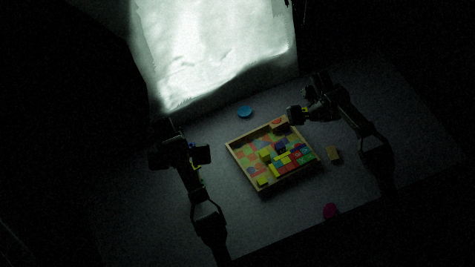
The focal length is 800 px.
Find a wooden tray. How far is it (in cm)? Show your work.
Pixel: (260, 139)
Edge pixels: (240, 170), (304, 138)
Size in pixels = √((304 - 240)² + (170 - 138)²) = 72 px
True size ≈ 24.0 cm
Depth = focal length × true size / size in pixels = 800 × 24.0 / 72 = 266.7 cm
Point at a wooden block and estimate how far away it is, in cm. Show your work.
Pixel: (274, 128)
Edge pixels: (269, 129), (287, 120)
Size in pixels = √((287 - 269)² + (129 - 120)²) = 20 px
True size ≈ 6.7 cm
Depth = focal length × true size / size in pixels = 800 × 6.7 / 20 = 268.0 cm
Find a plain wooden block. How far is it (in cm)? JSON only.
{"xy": [329, 150], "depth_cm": 263.1}
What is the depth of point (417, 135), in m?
2.64
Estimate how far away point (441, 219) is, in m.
2.84
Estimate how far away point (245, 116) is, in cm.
277.2
